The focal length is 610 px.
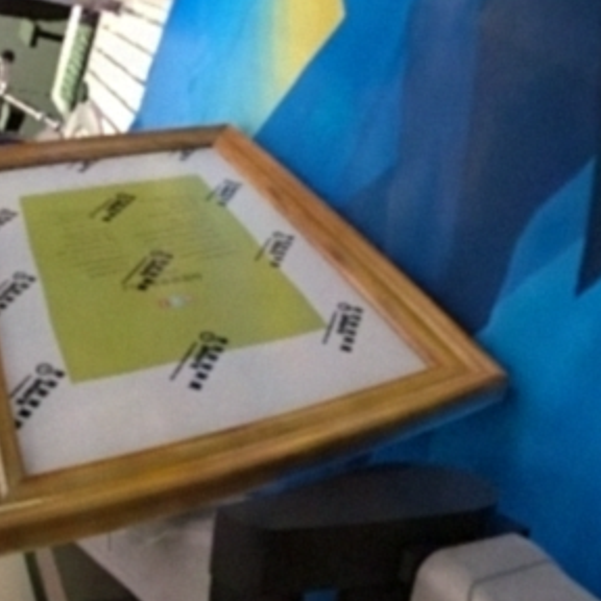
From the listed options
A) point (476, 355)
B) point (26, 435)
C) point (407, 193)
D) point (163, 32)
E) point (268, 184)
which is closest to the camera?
point (26, 435)

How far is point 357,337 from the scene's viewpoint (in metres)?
0.32

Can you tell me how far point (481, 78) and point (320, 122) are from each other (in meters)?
0.15

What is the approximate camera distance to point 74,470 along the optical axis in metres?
0.22

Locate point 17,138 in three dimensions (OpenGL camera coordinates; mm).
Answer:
(-362, 211, -706)

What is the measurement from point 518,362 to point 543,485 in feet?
0.21

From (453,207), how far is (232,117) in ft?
0.89

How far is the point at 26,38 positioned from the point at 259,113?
5.094 ft

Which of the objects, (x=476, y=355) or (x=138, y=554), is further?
(x=476, y=355)

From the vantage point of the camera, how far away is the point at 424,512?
0.695 feet

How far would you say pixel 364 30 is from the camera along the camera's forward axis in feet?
1.32

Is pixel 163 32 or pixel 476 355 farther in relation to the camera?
pixel 163 32

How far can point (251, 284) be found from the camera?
34.5cm

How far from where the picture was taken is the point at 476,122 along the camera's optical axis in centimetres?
32.8

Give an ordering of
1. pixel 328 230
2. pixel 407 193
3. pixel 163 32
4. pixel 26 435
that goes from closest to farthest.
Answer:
1. pixel 26 435
2. pixel 407 193
3. pixel 328 230
4. pixel 163 32

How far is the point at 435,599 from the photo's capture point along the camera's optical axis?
7.52 inches

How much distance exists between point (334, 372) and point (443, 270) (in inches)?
3.86

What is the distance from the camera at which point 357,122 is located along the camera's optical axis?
406 millimetres

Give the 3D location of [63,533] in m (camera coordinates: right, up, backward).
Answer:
(-0.083, -0.085, -0.197)

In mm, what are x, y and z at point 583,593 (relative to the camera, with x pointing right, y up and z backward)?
(104, -103, -185)

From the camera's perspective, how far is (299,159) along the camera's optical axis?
0.46 m

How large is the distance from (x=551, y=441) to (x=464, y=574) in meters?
0.12

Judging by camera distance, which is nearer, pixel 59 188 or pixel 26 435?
pixel 26 435
